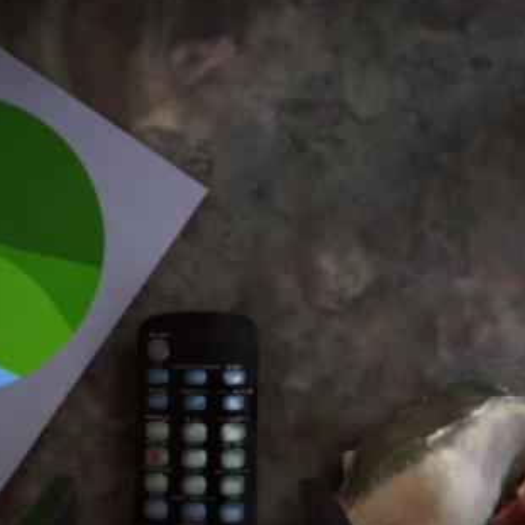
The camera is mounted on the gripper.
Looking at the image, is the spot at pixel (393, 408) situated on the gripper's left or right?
Right

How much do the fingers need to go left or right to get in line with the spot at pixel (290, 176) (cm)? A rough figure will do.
4 cm to the right

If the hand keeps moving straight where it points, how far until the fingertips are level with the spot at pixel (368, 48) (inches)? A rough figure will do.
3 in

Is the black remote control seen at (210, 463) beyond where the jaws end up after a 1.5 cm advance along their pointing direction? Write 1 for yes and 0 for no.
1

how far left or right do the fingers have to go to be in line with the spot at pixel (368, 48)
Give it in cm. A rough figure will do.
8 cm to the right

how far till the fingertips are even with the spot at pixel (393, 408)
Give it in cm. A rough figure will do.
7 cm

